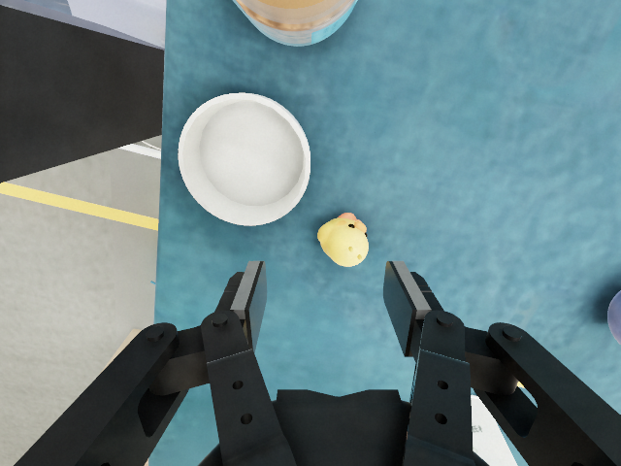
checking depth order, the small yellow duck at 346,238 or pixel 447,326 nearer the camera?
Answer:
Pixel 447,326.
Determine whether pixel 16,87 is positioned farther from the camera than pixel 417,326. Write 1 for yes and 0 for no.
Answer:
1
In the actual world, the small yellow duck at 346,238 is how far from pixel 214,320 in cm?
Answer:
Roughly 11.7 centimetres.
